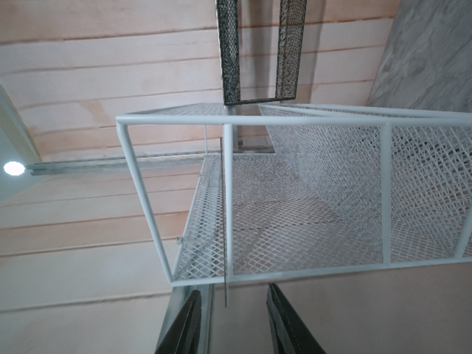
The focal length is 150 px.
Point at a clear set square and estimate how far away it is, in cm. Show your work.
Location: (226, 283)
Opposite edges: (221, 138), (227, 307)
Apparent size = √((227 - 221)² + (307 - 138)²) = 169 px
Actual size ≈ 12.5 cm
Depth = focal length · actual size / apparent size = 150 · 12.5 / 169 = 11.1 cm
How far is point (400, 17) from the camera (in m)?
0.303
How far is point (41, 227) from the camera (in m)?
0.246
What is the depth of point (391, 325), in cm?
11.9
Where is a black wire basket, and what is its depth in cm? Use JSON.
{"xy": [301, 35], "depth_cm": 22.2}
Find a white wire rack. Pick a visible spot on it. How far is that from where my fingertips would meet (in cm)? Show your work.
Where the fingertips would meet: at (233, 294), depth ≈ 8.1 cm
White wire rack: at (155, 115), depth ≈ 6.1 cm
Forward = object depth - fingertip depth = 6.1 - 8.1 = -2.0 cm
Right of the fingertips ≈ -3.2 cm
Down from the fingertips ≈ -9.1 cm
Straight-line distance = √(forward² + right² + down²) = √((-2.0)² + (-3.2)² + (-9.1)²) = 9.9 cm
